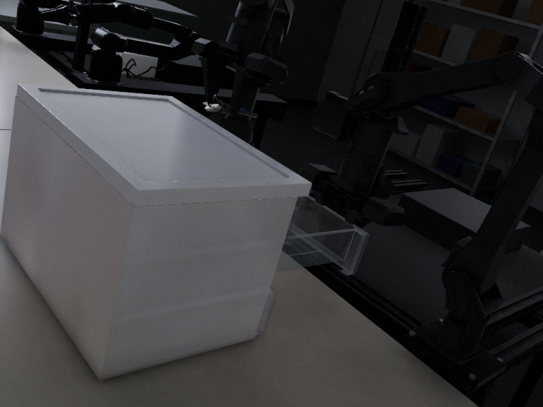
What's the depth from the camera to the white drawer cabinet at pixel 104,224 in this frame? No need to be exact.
62 cm.
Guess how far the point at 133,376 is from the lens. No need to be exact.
67 cm.
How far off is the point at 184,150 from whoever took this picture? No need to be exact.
73 cm.
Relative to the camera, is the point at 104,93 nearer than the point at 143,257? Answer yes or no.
No.
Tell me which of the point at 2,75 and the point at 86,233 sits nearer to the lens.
The point at 86,233.
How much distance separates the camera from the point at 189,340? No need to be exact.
72 cm.
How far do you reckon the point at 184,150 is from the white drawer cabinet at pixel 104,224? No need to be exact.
16 cm.
